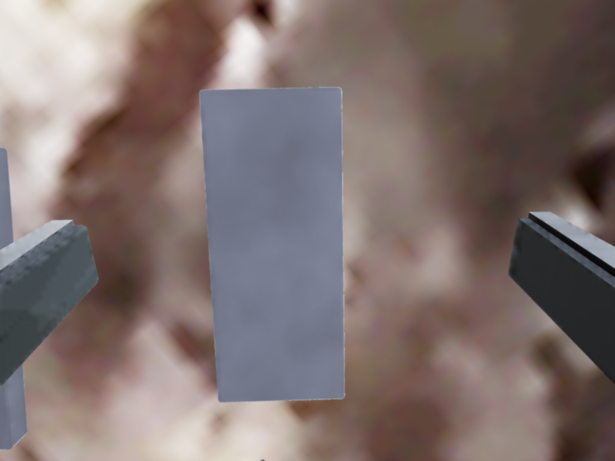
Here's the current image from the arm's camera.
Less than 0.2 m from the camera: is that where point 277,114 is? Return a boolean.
True

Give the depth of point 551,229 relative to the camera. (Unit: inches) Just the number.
2.9

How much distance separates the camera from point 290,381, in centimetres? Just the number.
12.3

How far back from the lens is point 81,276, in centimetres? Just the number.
7.7

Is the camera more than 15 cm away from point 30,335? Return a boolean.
False

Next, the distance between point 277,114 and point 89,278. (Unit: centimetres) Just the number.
6.1

